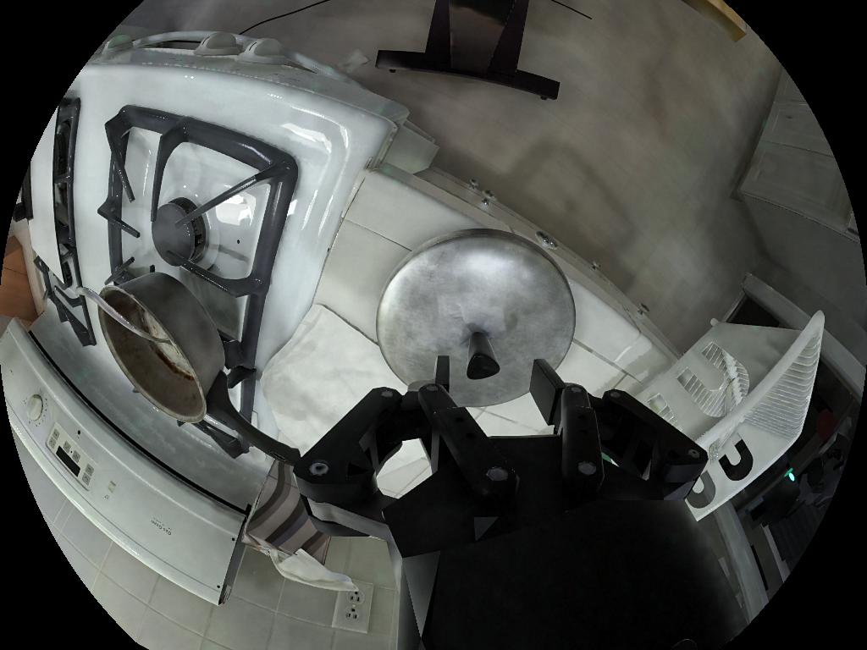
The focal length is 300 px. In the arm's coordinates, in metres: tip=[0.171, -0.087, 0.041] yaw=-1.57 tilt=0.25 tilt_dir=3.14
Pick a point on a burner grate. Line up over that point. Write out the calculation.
Burner grate: pixel (256, 289)
Spot straight below the gripper: (482, 327)
Offset right in the image ~ -0.190 m
Offset up in the image ~ 0.016 m
Image right, in the arm's axes = (cos(yaw), sin(yaw)) = (cos(-1.57), sin(-1.57)) = (0.001, -1.000)
Image up, in the arm's axes = (-sin(yaw), cos(yaw)) = (1.000, 0.001)
Move = offset right * image right + offset up * image up = -0.190 * (0.001, -1.000) + 0.016 * (1.000, 0.001) = (0.016, 0.190) m
Target = tip + move = (0.171, -0.087) + (0.016, 0.190) = (0.187, 0.103) m
Length of the move = sqrt(0.016**2 + 0.190**2) = 0.191 m
Lined up to begin with (within 0.02 m)? 0.191 >= 0.02, so no
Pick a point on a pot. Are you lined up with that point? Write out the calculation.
Pot: pixel (190, 379)
Spot straight below the gripper: (482, 327)
Offset right in the image ~ -0.321 m
Offset up in the image ~ -0.089 m
Image right, in the arm's axes = (cos(yaw), sin(yaw)) = (cos(-1.57), sin(-1.57)) = (0.001, -1.000)
Image up, in the arm's axes = (-sin(yaw), cos(yaw)) = (1.000, 0.001)
Move = offset right * image right + offset up * image up = -0.321 * (0.001, -1.000) + (-0.089) * (1.000, 0.001) = (-0.089, 0.321) m
Target = tip + move = (0.171, -0.087) + (-0.089, 0.321) = (0.082, 0.234) m
Length of the move = sqrt((-0.089)**2 + 0.321**2) = 0.333 m
Lined up (within 0.02 m)? 0.333 >= 0.02, so no
